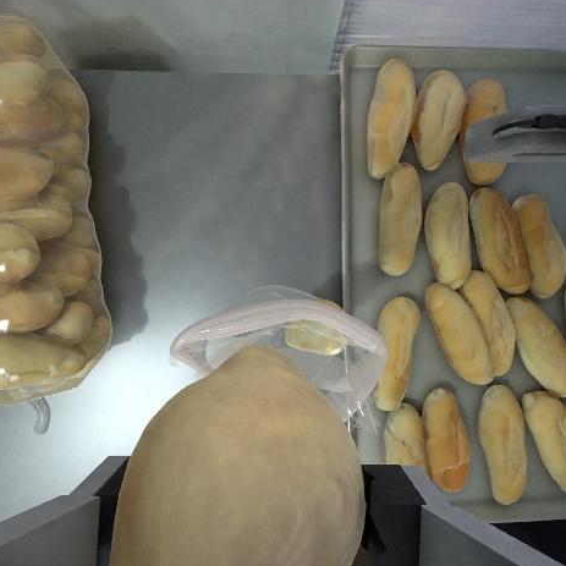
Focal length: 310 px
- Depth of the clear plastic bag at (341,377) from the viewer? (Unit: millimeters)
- I'd estimate 240 millimeters.
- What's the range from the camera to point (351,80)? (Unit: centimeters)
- 45 centimeters, roughly.
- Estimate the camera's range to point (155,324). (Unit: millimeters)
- Roughly 445 millimeters.
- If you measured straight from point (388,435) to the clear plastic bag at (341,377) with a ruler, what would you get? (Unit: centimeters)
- Just about 25 centimeters.
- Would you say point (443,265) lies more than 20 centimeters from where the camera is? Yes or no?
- Yes.
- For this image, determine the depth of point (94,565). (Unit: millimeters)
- About 61 millimeters.
